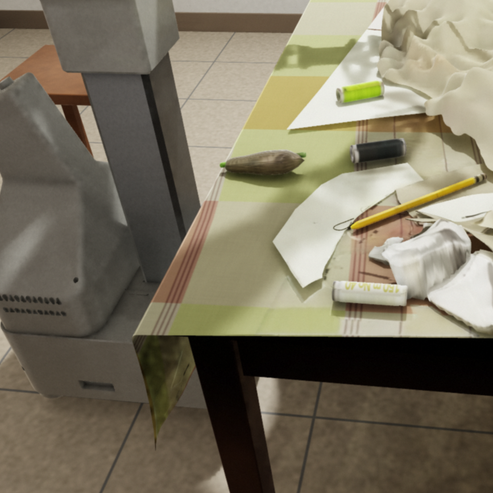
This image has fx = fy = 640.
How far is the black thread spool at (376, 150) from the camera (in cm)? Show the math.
Real span ≈ 6.7 cm
Endpoints: (350, 154), (406, 146)
Span in the image = √((406 − 350)² + (154 − 146)²) = 57 px
Depth = focal length × real span / span in the image = 640 × 6.7 / 57 = 75.2 cm
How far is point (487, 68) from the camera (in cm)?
91.0
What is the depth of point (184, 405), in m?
1.379
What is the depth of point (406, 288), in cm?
57.0
